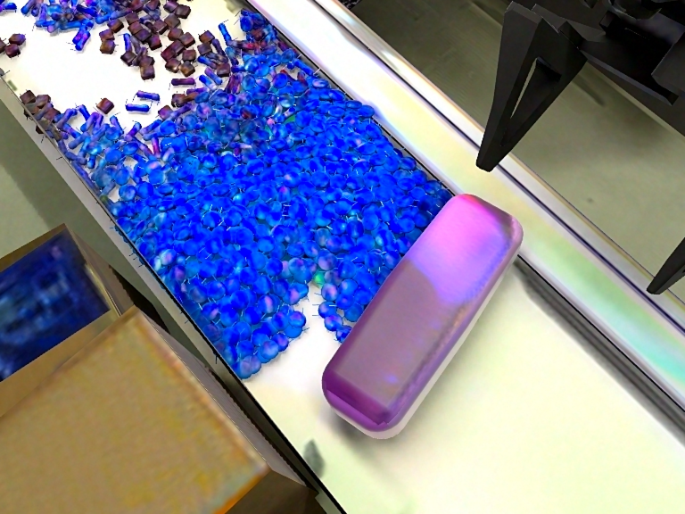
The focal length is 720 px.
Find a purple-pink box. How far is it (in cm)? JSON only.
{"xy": [454, 293], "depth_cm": 40.3}
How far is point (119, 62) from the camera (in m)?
0.548
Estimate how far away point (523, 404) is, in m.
0.422
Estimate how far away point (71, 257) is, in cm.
43.5
